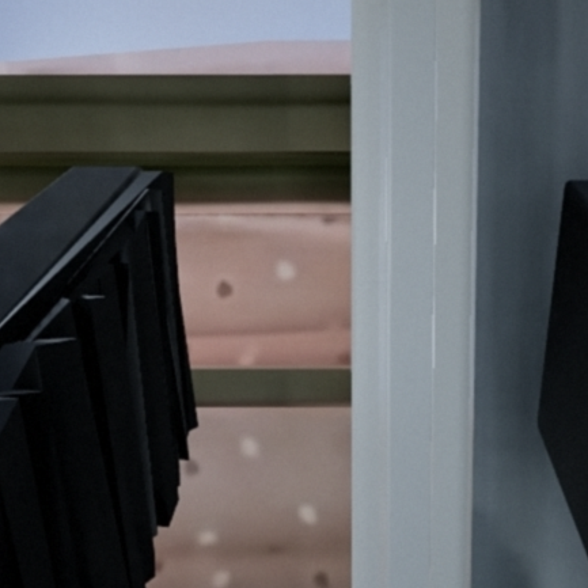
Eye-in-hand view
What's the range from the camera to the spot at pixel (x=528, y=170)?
It's roughly 116 mm from the lens.
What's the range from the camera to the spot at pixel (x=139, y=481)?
It's roughly 65 mm from the lens.
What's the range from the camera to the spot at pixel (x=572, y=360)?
It's roughly 73 mm from the lens.
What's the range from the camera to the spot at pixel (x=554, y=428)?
It's roughly 79 mm from the lens.
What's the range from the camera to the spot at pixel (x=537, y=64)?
It's roughly 116 mm from the lens.
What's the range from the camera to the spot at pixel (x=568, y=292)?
It's roughly 75 mm from the lens.
